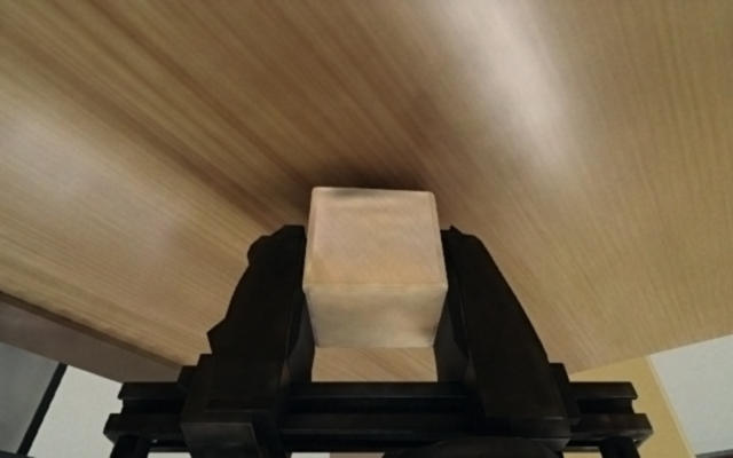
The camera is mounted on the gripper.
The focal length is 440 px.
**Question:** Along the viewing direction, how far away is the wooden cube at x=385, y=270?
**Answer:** 9.4 centimetres

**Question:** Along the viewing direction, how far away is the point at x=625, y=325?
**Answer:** 18.7 centimetres

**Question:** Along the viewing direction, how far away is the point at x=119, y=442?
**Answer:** 8.0 centimetres

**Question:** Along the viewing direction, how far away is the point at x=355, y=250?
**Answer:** 9.8 centimetres

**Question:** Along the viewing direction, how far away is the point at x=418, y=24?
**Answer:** 9.1 centimetres

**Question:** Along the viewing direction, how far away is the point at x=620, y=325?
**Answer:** 18.7 centimetres

